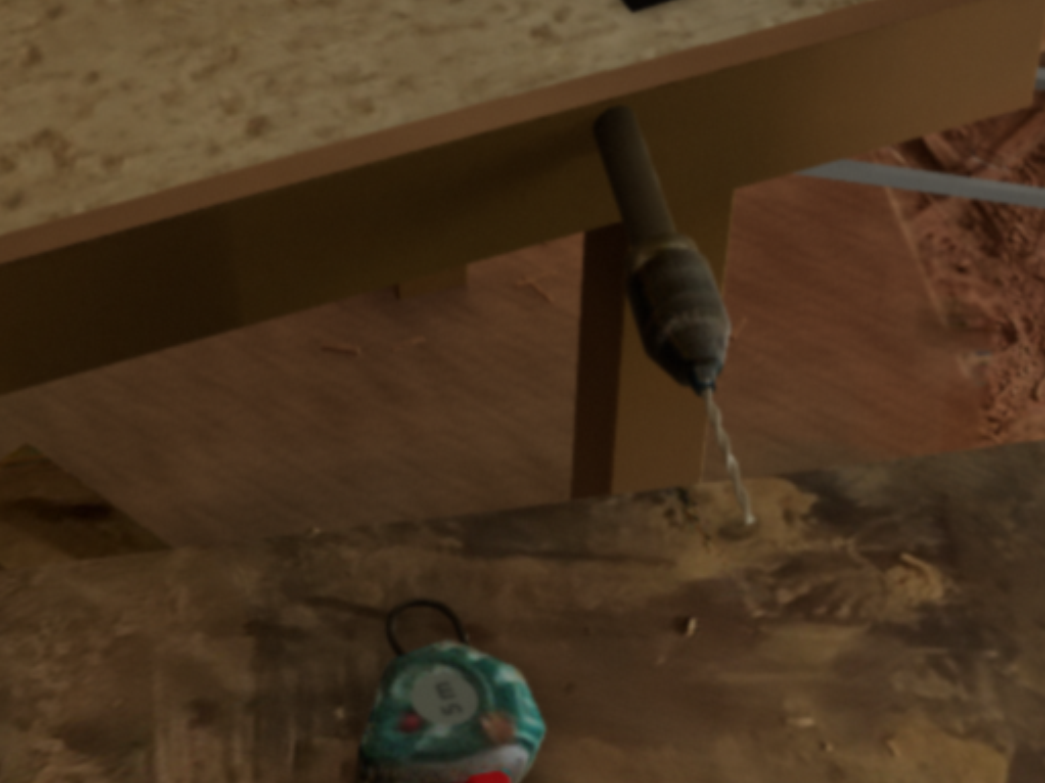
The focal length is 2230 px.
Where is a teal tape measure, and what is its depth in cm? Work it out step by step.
Location: (448, 724)
Edge pixels: (374, 700), (541, 738)
Apparent size = √((541 − 374)² + (738 − 700)²) = 171 px
Real size ≈ 7.3 cm
Depth = focal length × real size / apparent size = 2230 × 7.3 / 171 = 95.2 cm
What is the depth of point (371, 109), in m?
1.161
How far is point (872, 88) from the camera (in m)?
1.220
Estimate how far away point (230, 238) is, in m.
1.176
